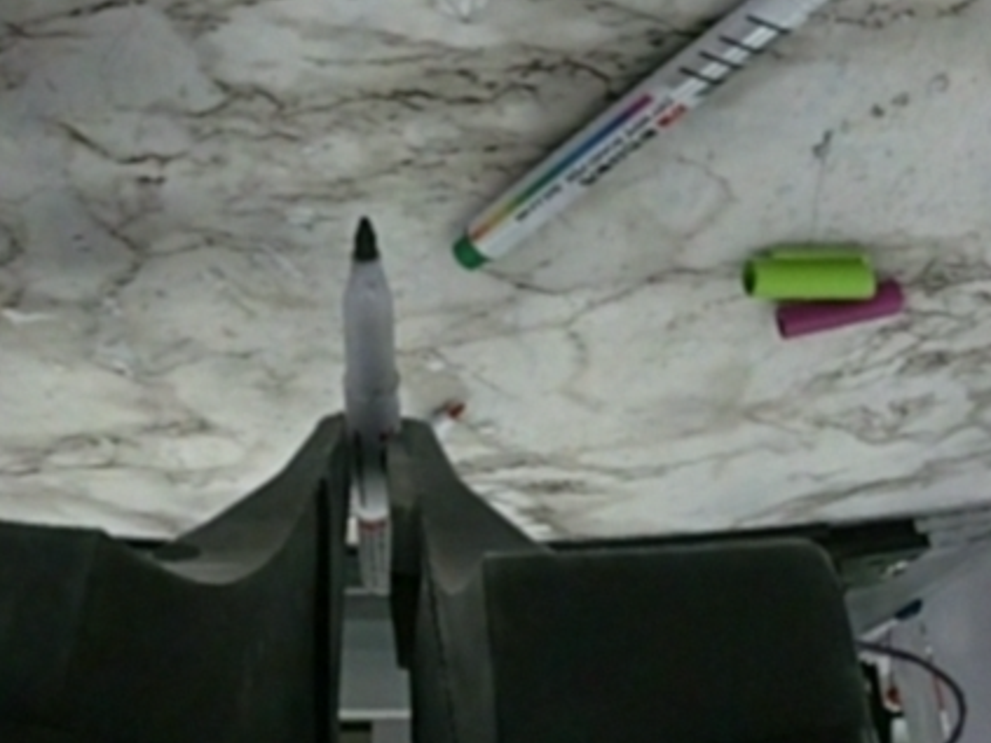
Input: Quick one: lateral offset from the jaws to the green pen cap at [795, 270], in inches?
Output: right 4.5 inches
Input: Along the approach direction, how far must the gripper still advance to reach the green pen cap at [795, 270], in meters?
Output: approx. 0.053 meters
